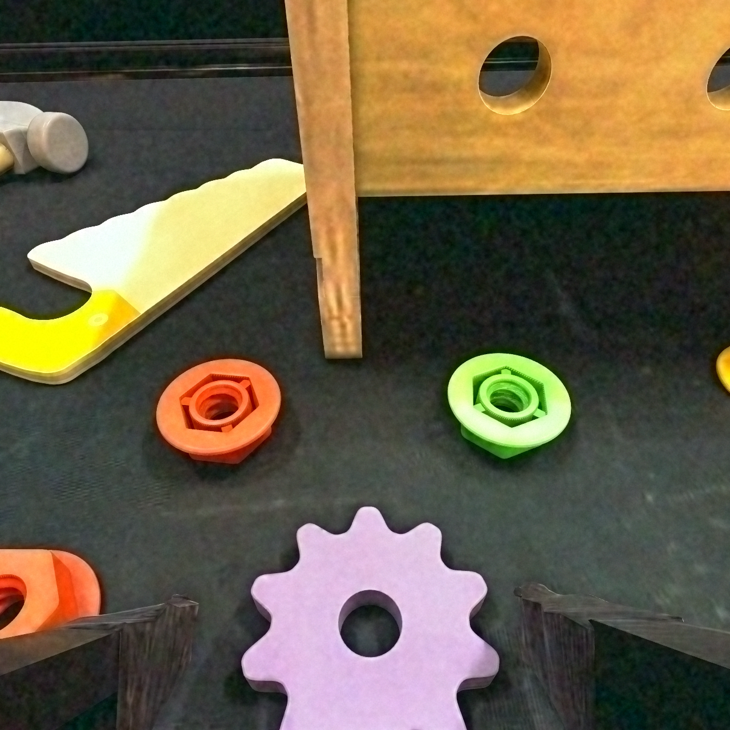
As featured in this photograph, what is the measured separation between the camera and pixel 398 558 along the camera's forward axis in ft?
0.397

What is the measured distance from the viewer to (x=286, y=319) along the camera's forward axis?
193 millimetres

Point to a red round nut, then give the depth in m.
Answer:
(249,428), 0.142 m

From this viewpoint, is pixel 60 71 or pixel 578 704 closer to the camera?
pixel 578 704

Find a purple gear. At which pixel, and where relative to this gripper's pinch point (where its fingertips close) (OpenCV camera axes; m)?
[317,701], offset (-0.008, 0.013, -0.009)

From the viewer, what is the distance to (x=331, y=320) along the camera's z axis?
0.540 ft

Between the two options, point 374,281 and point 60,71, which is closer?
point 374,281

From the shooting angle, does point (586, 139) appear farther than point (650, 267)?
No

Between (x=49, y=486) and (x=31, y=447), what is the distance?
0.016 m

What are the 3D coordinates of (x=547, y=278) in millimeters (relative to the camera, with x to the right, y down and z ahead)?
(72, -34, 209)

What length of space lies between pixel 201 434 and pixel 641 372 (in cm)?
13.9

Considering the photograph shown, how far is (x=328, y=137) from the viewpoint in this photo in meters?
0.124

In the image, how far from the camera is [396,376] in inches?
6.82

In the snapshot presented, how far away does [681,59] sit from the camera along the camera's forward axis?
0.119 metres

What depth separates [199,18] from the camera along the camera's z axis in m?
0.367

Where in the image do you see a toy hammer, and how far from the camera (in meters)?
(48,140), 0.250 meters

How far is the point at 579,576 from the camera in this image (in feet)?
0.419

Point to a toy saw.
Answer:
[230,217]

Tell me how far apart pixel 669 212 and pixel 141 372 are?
0.234 metres

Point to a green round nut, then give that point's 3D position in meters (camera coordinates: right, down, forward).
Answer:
[535,417], at (0.047, 0.015, 0.147)

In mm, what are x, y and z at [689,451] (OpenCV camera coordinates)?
(93, 25, 152)

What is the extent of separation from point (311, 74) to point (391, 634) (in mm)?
124
